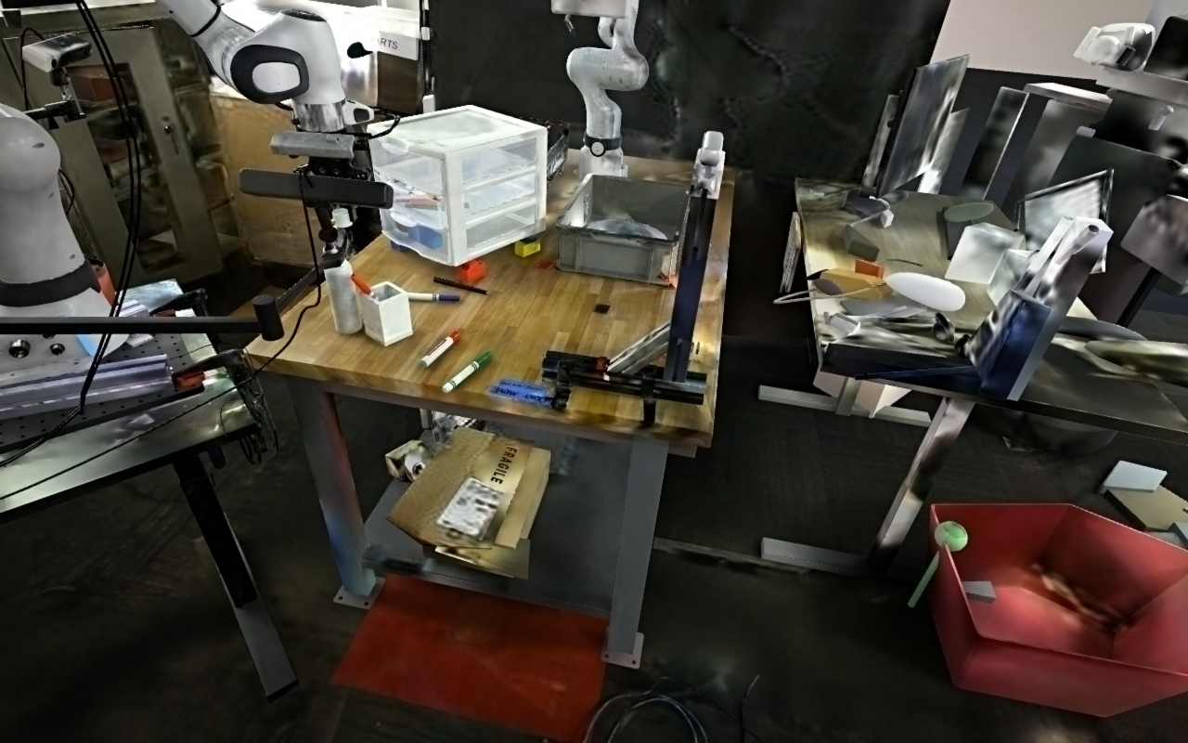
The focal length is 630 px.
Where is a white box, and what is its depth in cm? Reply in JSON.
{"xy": [390, 311], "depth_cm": 121.9}
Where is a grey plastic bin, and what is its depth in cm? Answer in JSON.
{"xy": [659, 210], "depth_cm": 180.8}
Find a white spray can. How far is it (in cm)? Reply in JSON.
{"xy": [342, 292], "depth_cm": 121.9}
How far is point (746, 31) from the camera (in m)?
2.10
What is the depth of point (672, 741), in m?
1.40
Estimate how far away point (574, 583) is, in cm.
153.4
